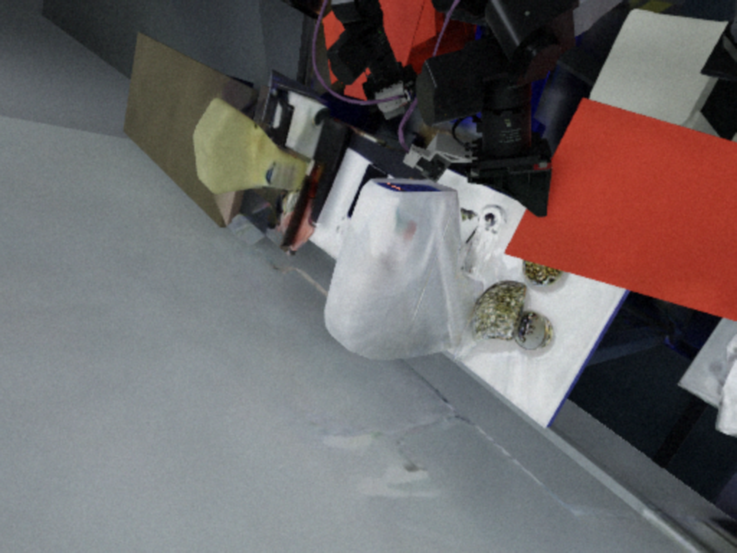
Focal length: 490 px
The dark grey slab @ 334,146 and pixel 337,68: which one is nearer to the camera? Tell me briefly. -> Pixel 337,68 is closer.
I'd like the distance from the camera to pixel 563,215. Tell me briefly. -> Estimated at 64.8 cm.
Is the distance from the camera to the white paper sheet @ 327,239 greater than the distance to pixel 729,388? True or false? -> True
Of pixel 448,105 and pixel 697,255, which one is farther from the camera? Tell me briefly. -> Pixel 697,255 is further.
